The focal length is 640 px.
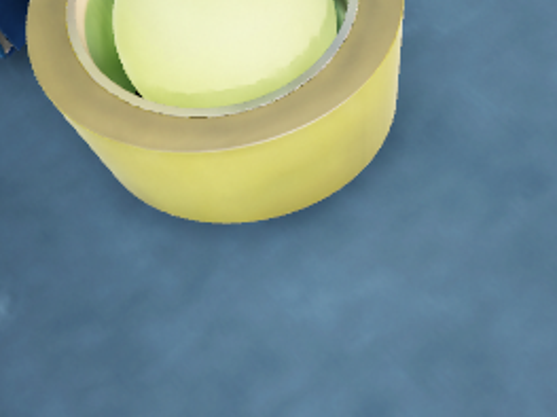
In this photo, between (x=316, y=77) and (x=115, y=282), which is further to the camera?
(x=115, y=282)

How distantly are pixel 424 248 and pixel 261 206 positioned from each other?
0.051 metres

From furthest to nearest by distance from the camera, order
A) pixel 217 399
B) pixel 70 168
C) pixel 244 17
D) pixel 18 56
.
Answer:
pixel 18 56, pixel 70 168, pixel 217 399, pixel 244 17

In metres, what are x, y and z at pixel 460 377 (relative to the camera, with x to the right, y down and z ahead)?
(0.051, 0.048, 0.179)

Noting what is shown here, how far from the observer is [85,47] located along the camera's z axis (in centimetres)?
18.0

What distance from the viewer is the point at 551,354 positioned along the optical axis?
0.178 metres

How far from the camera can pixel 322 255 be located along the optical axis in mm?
198

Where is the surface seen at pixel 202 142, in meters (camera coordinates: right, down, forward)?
(-0.018, -0.016, 0.161)

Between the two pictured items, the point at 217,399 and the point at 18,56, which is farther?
the point at 18,56

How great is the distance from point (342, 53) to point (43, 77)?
0.078 metres

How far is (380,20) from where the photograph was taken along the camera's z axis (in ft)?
0.552

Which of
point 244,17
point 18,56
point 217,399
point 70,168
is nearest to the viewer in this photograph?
point 244,17

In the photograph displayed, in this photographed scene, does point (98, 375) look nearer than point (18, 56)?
Yes

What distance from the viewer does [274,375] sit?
186mm

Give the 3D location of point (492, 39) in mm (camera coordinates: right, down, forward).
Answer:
(76, -60, 219)

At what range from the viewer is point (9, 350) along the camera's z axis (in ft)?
0.654

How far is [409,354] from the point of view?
0.601ft

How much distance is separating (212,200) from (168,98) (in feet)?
0.102

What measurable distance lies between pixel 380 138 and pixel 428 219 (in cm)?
3.0

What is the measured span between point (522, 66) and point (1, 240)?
180mm

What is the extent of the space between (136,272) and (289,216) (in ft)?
0.161

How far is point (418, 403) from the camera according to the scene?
0.584 ft

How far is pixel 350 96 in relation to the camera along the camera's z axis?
6.33 inches
